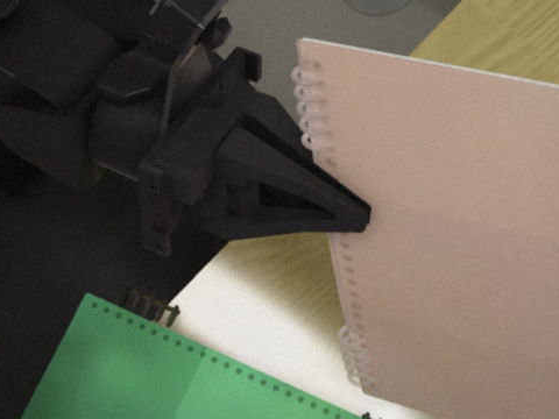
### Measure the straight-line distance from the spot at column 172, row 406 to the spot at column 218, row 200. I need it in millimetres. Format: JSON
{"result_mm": 279}

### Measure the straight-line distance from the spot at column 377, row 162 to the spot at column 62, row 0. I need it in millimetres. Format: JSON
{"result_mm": 932}

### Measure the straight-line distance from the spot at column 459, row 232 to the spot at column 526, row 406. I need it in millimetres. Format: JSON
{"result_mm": 130}

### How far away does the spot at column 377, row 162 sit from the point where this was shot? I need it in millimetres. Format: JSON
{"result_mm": 591}

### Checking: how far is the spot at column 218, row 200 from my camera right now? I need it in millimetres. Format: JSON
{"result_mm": 624}

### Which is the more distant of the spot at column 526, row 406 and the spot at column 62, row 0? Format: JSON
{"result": "spot at column 62, row 0"}

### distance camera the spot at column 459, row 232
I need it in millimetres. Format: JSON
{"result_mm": 594}

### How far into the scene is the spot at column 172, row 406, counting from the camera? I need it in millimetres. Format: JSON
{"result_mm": 861}

